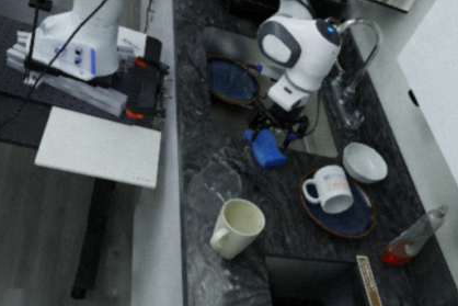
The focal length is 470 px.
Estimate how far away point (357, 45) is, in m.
1.676
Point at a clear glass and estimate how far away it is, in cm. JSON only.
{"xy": [206, 202], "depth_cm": 99.8}
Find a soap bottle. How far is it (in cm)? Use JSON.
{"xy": [412, 246], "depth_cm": 116.3}
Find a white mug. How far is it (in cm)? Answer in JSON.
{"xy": [332, 182], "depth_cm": 118.2}
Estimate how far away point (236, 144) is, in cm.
125.3
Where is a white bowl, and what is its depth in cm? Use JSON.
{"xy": [362, 158], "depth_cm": 142.2}
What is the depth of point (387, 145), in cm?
142.3
